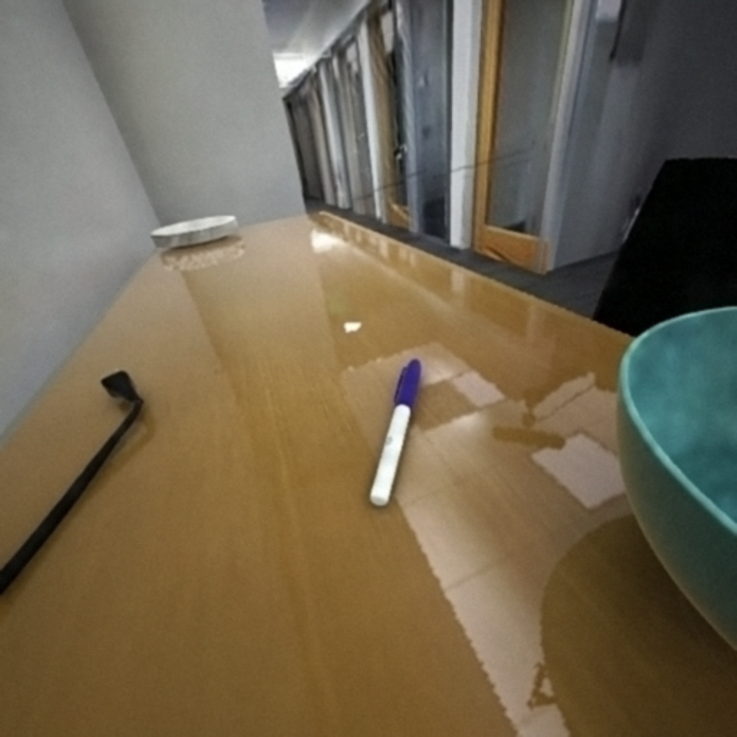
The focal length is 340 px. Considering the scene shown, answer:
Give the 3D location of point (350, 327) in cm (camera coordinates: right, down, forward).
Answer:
(-2.1, -4.7, 38.8)

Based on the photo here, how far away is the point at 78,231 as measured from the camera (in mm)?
638

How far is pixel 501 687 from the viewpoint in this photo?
124 mm

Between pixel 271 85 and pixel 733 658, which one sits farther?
pixel 271 85

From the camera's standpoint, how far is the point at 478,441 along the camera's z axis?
222mm

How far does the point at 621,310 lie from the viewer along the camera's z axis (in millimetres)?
331

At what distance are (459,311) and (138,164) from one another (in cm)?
142.8

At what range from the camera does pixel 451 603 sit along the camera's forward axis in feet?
0.484

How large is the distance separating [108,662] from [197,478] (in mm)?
97

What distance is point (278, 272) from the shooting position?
61.3cm

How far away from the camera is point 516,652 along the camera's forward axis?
0.131m

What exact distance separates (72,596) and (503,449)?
0.812ft

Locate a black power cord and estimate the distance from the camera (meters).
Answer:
(120, 387), 0.300 meters

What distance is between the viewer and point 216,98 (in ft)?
3.987

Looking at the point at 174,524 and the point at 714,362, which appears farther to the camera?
the point at 174,524

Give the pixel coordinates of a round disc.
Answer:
(174,231)

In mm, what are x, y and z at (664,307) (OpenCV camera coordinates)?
(272, -56, 311)

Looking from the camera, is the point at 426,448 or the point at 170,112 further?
the point at 170,112

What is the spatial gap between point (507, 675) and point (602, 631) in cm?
4.3
